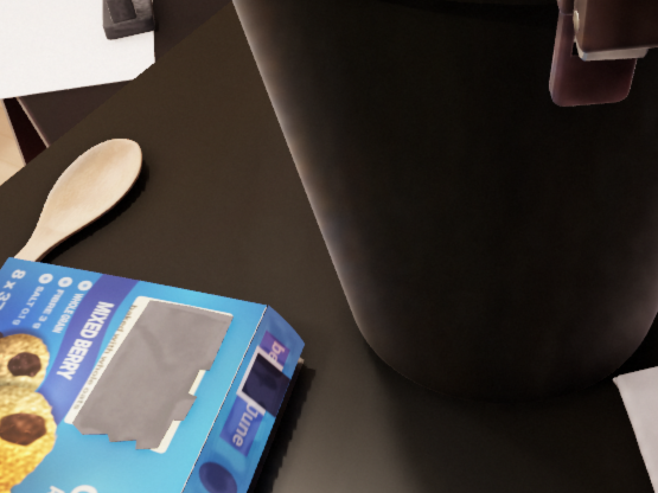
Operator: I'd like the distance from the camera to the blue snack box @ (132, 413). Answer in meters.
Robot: roughly 0.519 meters
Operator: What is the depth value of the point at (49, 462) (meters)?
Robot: roughly 0.503 meters
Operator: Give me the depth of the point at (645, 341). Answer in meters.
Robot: roughly 0.575 meters
